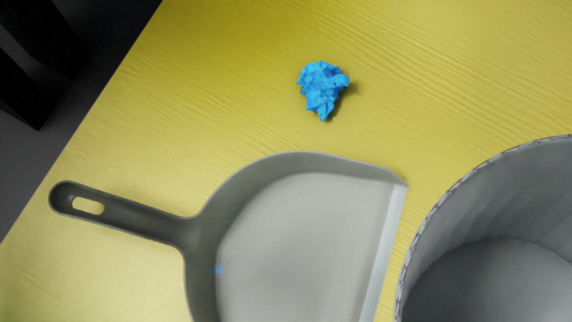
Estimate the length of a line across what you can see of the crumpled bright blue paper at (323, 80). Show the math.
True span ~ 4.4 cm
Endpoints: (305, 105), (334, 65)
Span in the image = sqrt((334 - 305)**2 + (105 - 65)**2) = 49 px
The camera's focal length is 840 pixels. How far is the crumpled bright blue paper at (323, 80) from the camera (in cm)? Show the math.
Depth = focal length * true span / span in the image = 840 * 4.4 / 49 = 75.4 cm
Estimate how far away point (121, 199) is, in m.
0.683
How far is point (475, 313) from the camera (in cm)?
72.0
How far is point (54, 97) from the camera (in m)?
1.292
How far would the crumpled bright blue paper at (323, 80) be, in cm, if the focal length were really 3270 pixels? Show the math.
Depth = focal length * true span / span in the image = 3270 * 4.4 / 49 = 293.6 cm
